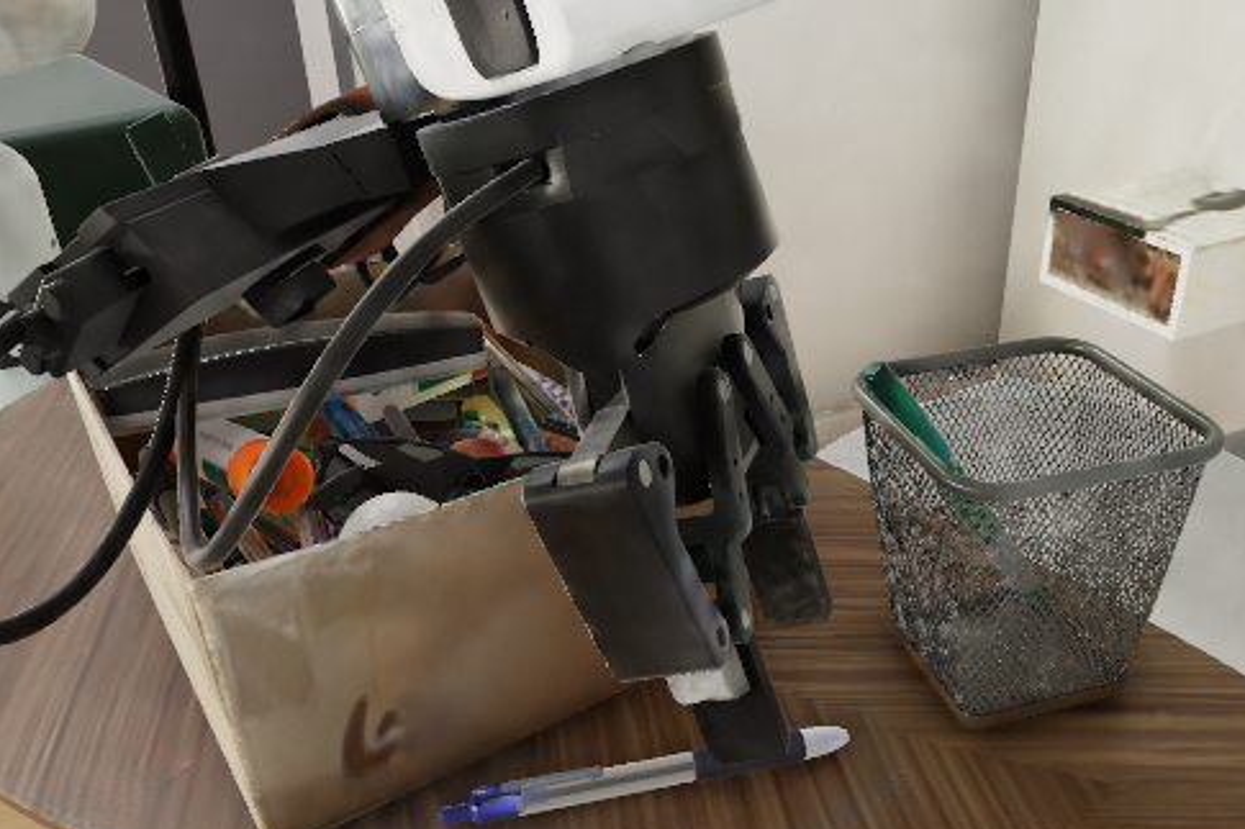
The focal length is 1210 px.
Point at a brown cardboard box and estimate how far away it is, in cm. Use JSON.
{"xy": [468, 630], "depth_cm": 39.6}
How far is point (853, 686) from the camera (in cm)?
45.9
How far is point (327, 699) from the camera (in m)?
0.376
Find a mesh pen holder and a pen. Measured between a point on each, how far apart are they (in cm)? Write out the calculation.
Mesh pen holder: pixel (1089, 683), depth ~ 44.0 cm
Pen: pixel (653, 773), depth ~ 40.7 cm
Difference across the image ~ 15.8 cm
Depth difference = 44.0 - 40.7 = 3.3 cm
Distance = sqrt(difference across the image**2 + depth difference**2) = sqrt(15.8**2 + 3.3**2) = 16.1 cm
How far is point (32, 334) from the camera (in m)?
0.232
